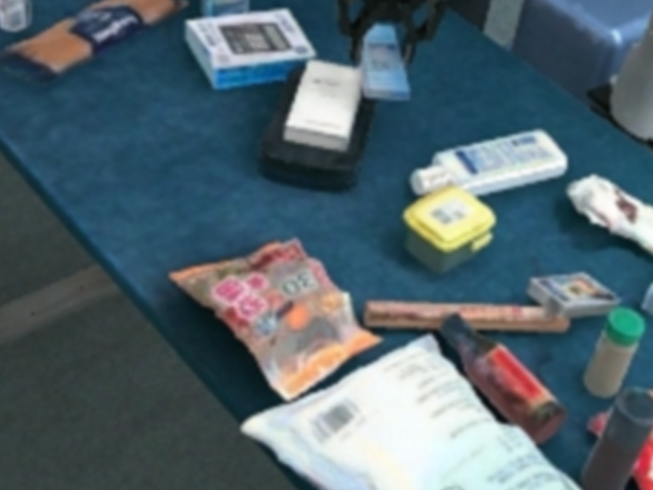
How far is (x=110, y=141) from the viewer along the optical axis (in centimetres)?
134.6

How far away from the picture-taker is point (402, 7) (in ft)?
4.196

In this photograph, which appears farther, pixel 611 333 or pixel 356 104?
pixel 356 104

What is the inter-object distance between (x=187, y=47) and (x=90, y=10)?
0.462ft

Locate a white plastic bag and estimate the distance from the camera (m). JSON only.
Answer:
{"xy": [419, 419], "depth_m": 1.017}

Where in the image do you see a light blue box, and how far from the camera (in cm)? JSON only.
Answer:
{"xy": [390, 81], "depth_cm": 131.0}

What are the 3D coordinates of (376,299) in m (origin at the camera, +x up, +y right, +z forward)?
(-0.060, 0.056, 1.201)

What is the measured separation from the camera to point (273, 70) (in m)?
1.462

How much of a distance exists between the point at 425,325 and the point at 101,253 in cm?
36.3

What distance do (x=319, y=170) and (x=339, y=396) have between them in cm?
34.5

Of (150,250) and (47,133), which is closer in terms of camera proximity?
(150,250)

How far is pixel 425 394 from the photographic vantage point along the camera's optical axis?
3.409 ft

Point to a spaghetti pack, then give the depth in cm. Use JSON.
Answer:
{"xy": [70, 53], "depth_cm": 143.7}

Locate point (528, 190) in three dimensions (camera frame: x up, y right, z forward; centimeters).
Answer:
(6.9, 26.0, 136.4)

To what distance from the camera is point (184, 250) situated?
4.021 ft

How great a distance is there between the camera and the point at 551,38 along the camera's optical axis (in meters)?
1.711

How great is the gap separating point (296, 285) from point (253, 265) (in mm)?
52

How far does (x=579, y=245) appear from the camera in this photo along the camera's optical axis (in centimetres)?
129.9

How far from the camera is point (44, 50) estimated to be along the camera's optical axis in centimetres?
143.2

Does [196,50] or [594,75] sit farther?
[594,75]
